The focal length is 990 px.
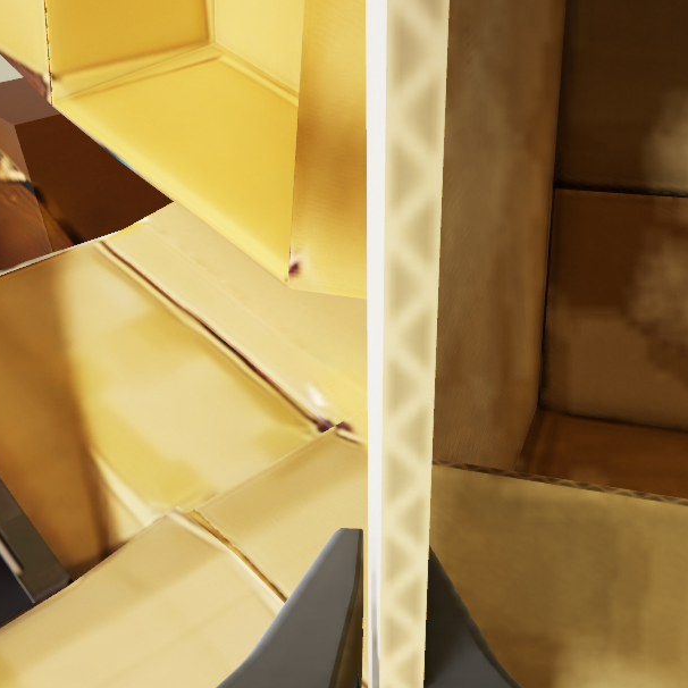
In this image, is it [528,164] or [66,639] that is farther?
[66,639]

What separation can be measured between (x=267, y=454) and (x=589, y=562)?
44.6 cm

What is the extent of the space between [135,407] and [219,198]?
0.160 metres

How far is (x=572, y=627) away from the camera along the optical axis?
0.254 metres

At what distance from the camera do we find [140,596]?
1.811 feet

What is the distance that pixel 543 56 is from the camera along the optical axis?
38.5 centimetres

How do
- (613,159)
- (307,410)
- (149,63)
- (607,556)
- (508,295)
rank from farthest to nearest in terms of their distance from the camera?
(149,63) → (307,410) → (613,159) → (508,295) → (607,556)

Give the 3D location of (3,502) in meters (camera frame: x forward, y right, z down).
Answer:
(0.577, -0.196, 0.091)

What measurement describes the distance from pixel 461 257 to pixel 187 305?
0.531 metres

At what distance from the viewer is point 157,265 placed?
835 mm

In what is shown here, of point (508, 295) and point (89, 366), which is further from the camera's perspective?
point (89, 366)

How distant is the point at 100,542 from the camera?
616mm

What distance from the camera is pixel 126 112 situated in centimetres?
80.0

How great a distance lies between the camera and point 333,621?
86 mm

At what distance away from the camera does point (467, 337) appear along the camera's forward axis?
313mm

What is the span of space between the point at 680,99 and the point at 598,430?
170 mm

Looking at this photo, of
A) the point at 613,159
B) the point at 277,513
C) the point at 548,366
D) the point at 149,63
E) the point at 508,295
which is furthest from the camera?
the point at 149,63

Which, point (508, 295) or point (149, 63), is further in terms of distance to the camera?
point (149, 63)

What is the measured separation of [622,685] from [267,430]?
1.494 ft

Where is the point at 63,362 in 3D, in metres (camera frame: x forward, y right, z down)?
(0.740, -0.209, 0.014)

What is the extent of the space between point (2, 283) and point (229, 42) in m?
0.286

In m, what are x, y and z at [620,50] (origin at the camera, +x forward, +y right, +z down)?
(0.431, 0.122, -0.129)

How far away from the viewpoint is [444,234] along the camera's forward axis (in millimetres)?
258
